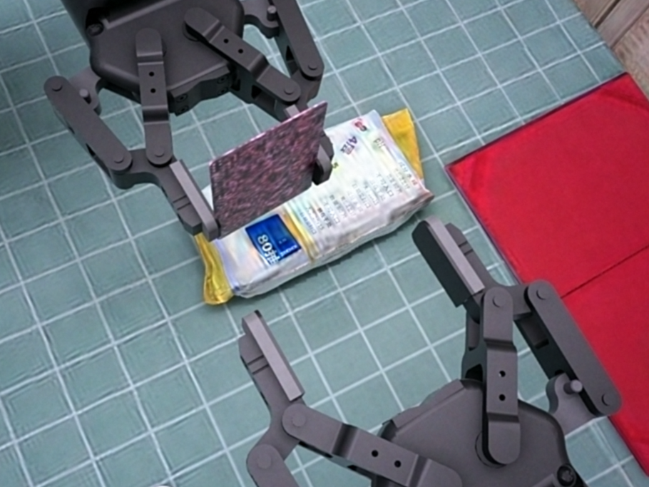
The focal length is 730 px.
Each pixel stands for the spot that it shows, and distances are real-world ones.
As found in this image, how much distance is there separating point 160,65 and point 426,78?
40.4cm

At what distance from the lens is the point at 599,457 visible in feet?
2.008

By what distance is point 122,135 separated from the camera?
2.128 feet

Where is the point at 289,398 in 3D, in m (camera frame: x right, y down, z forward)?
(-0.013, 0.058, 0.273)

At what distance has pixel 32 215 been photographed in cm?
61.6

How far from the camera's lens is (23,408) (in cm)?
56.7

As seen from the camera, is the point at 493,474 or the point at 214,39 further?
the point at 214,39

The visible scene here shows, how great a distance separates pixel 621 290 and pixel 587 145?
144 mm

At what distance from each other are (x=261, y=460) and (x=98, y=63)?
0.686 ft

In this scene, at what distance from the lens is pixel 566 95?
721 millimetres

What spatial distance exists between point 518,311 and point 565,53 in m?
0.515

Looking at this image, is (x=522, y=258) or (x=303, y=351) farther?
(x=522, y=258)

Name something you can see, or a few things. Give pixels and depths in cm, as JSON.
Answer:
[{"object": "pink card", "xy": [287, 160], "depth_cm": 33.3}]

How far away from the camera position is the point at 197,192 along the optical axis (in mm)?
341

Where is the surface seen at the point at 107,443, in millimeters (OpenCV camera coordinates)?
(-169, 155, 567)

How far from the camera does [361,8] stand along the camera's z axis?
72.2 centimetres

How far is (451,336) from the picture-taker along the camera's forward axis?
2.063ft

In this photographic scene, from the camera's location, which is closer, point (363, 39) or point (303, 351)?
point (303, 351)
